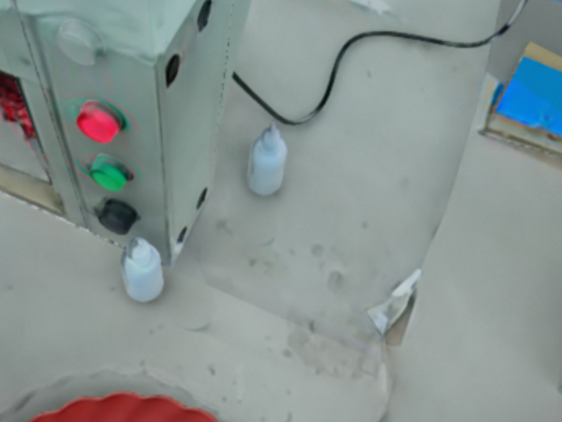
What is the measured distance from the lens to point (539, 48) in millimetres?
791

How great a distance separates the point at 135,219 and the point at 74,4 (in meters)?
0.226

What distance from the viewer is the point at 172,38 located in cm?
40.7

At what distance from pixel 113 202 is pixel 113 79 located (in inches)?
6.28

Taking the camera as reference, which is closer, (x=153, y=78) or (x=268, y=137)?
(x=153, y=78)

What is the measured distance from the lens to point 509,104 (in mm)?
743

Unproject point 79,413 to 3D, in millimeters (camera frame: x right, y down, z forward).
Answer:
(-151, 151, 538)

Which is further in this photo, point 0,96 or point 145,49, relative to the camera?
point 0,96

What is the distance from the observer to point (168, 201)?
1.772ft

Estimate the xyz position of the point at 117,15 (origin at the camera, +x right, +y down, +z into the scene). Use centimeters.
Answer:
(-8.4, -10.0, 36.8)

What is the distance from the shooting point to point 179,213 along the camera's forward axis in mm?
590

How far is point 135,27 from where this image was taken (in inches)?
14.61

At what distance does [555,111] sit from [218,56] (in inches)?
15.40

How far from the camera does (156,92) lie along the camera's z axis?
416 millimetres

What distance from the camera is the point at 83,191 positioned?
0.579m

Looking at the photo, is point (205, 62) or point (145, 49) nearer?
point (145, 49)

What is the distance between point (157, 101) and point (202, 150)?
15.8 cm
